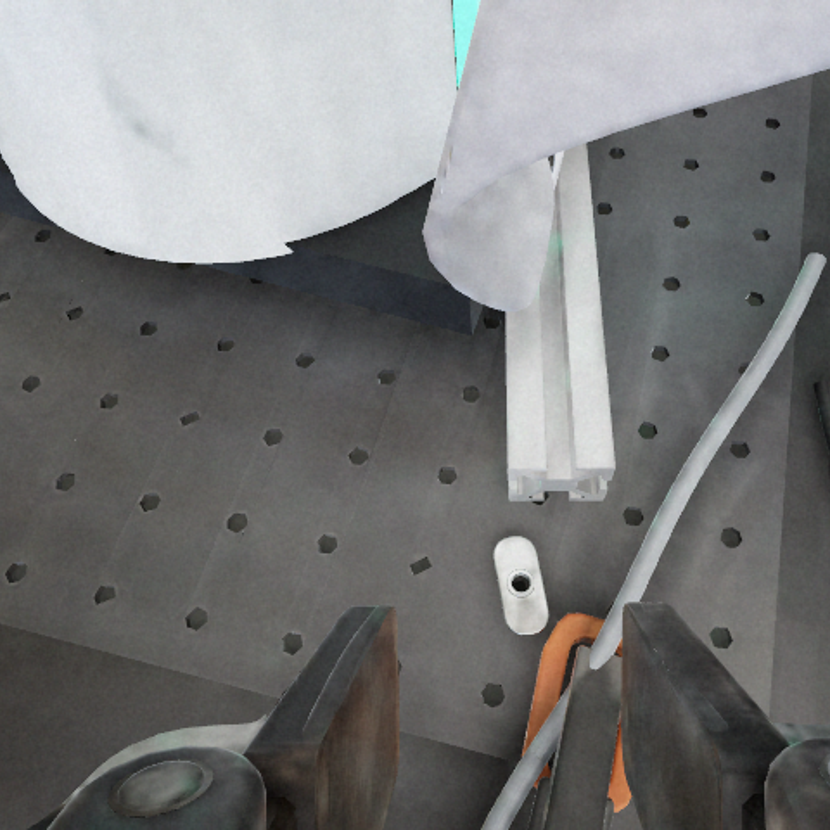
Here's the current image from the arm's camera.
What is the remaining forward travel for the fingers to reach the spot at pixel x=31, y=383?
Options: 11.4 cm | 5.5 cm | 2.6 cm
11.4 cm

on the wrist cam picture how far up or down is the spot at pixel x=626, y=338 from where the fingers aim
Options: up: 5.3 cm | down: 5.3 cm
up: 5.3 cm

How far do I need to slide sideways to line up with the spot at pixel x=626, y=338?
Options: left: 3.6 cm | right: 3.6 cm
right: 3.6 cm

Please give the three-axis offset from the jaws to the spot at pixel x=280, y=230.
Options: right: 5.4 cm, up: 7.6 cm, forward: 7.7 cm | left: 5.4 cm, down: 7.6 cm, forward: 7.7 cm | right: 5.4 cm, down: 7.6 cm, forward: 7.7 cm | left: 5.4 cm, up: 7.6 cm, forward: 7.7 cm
left: 5.4 cm, up: 7.6 cm, forward: 7.7 cm

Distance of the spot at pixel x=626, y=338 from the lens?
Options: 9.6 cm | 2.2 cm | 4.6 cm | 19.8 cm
19.8 cm

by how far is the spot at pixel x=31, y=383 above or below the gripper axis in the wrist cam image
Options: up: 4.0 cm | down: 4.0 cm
up: 4.0 cm

